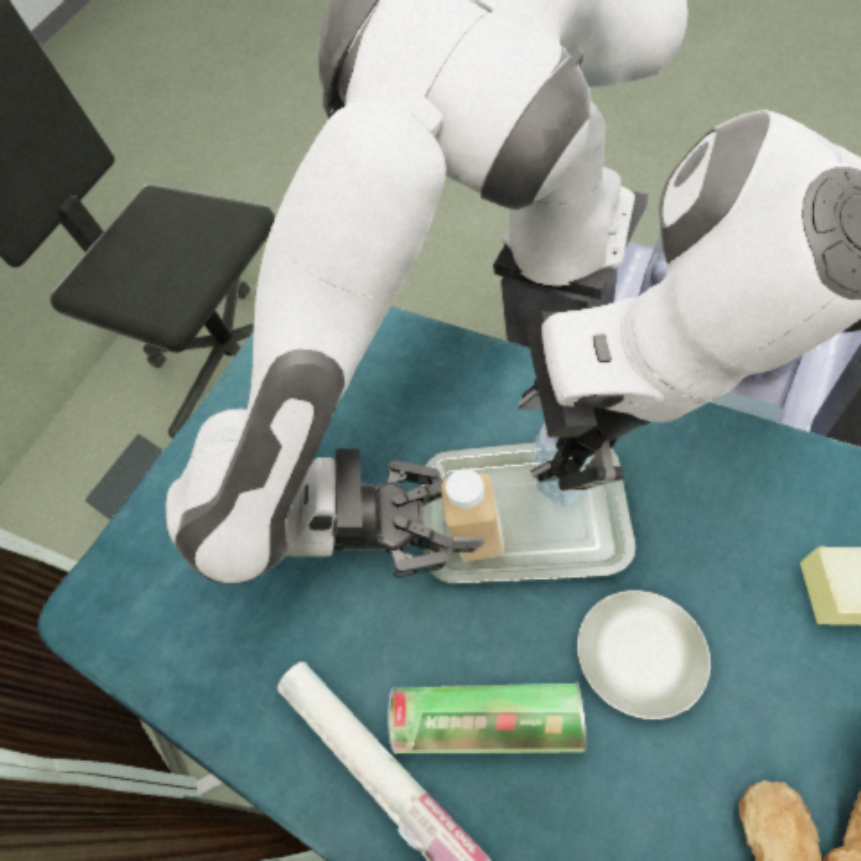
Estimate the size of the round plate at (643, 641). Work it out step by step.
Real size ≈ 13.4 cm
Edges: (578, 654), (710, 654)
Size in pixels = 710 - 578 = 132 px
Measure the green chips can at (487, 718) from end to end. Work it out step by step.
Real size ≈ 19.5 cm
Edges: (389, 718), (584, 718)
Size in pixels = 584 - 389 = 195 px
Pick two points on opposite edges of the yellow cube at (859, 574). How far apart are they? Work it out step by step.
Real size ≈ 7.6 cm
Edges: (859, 547), (859, 623)
Size in pixels = 623 - 547 = 76 px
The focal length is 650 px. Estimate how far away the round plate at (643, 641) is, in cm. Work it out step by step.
Depth = focal length × real size / size in pixels = 650 × 13.4 / 132 = 66.0 cm
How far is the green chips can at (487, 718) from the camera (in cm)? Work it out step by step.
Depth = focal length × real size / size in pixels = 650 × 19.5 / 195 = 65.0 cm
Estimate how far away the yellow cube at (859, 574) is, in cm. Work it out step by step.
Depth = focal length × real size / size in pixels = 650 × 7.6 / 76 = 65.0 cm
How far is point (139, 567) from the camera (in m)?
0.916
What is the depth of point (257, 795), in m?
0.732
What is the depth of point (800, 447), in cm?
78.6
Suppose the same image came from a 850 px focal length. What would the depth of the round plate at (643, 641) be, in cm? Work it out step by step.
Depth = focal length × real size / size in pixels = 850 × 13.4 / 132 = 86.3 cm
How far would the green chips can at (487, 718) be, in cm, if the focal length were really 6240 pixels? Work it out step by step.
Depth = focal length × real size / size in pixels = 6240 × 19.5 / 195 = 624.0 cm
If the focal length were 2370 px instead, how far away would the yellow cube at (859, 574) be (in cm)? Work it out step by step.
Depth = focal length × real size / size in pixels = 2370 × 7.6 / 76 = 237.0 cm
